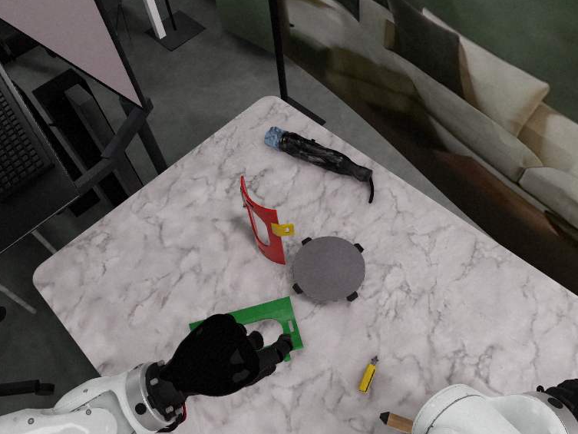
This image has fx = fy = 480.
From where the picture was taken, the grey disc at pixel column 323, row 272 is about 34.1in away.
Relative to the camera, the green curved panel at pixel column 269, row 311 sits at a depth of 34.4in.
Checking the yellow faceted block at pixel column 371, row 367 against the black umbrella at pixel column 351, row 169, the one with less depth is the yellow faceted block.
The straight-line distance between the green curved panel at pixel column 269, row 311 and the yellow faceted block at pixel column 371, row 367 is 8.0in.
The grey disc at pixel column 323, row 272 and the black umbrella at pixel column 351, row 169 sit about 10.0in from each other.
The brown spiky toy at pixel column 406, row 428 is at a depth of 27.3in.
